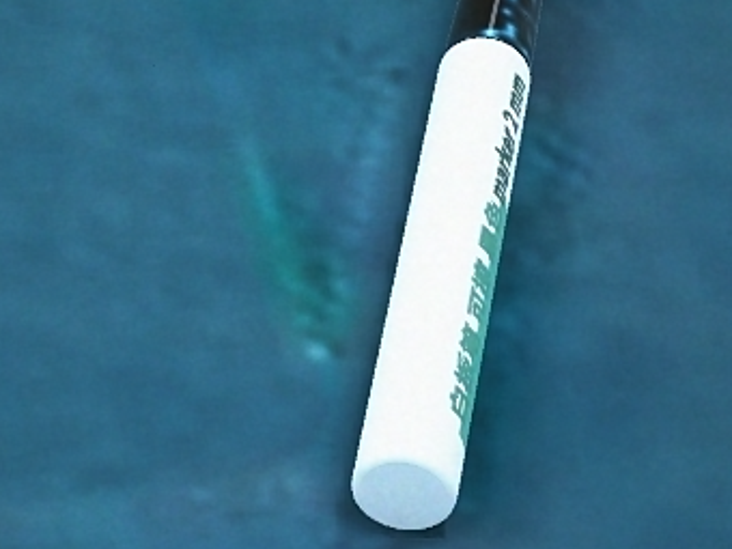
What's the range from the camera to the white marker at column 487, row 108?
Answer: 53.4 centimeters.
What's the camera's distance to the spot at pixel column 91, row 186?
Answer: 54.1 centimeters.
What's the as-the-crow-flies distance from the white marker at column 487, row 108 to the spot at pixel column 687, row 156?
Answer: 3.8 centimeters.
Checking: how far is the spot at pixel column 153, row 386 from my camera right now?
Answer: 50.5 centimeters.
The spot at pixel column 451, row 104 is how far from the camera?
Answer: 53.6 centimeters.
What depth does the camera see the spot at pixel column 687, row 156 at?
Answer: 54.9 centimeters.
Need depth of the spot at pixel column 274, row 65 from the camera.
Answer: 56.6 centimeters.
